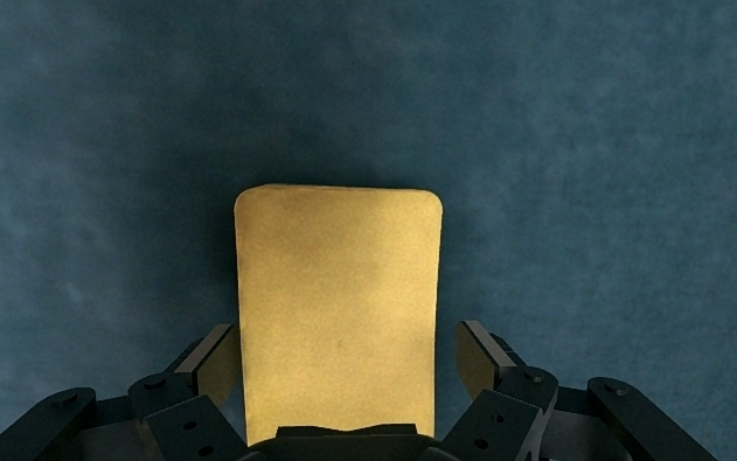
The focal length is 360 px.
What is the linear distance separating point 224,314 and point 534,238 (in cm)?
14.4

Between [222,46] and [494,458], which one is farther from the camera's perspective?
[222,46]

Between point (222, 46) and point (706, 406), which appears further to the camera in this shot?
point (706, 406)

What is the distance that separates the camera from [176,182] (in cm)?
14.9

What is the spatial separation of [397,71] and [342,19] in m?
0.030

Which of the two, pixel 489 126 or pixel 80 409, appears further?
pixel 489 126

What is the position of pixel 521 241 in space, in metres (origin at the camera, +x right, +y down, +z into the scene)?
(0.070, 0.005, 0.162)

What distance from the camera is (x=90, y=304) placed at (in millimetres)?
156

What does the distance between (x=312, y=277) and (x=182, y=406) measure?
61 millimetres

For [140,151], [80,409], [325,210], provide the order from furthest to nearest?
[140,151] > [325,210] > [80,409]

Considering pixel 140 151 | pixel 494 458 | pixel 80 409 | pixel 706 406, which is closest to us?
pixel 494 458

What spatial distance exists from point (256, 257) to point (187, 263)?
48mm

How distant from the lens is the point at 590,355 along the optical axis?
174 millimetres

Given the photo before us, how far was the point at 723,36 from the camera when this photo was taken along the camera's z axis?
0.152 meters

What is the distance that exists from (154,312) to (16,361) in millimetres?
65

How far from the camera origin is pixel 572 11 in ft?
0.482

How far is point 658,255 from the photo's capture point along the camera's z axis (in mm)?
168

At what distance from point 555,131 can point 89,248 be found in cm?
20.6

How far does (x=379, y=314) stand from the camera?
13.3 centimetres

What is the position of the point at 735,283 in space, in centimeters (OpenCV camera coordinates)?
(17.7, 2.5, 17.2)

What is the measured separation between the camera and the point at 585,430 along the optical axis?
0.090 metres

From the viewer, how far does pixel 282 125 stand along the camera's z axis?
14.8cm

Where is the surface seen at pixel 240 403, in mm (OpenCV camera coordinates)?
(-61, 82, 168)
